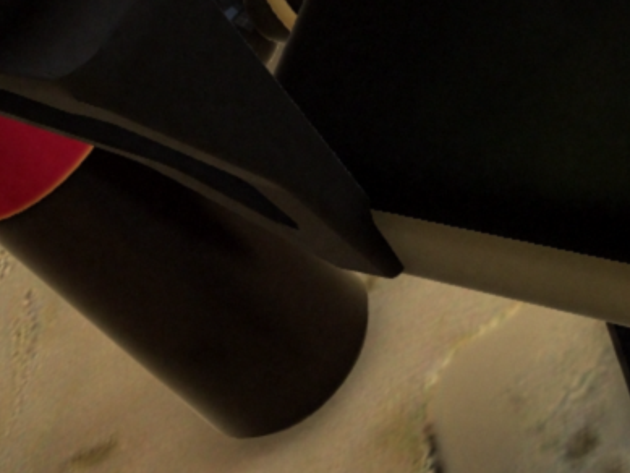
Give me the depth of the point at column 452, row 216.
41.1 centimeters, roughly.
Compare the depth of the point at column 89, row 255 and the point at column 259, row 73. Which is farther?
Probably the point at column 89, row 255.
Tell me the distance between the point at column 13, row 89 and the point at column 259, row 73.
It comes to 3.1 centimeters.
Give me the direct distance from the point at column 219, row 200 to the point at column 89, row 255.
It's about 26.3 centimeters.
The point at column 219, row 200 is how far from the camera?
Around 44.0 centimeters.
What is the depth value of the point at column 475, row 25?
I'd say 43.3 centimeters.
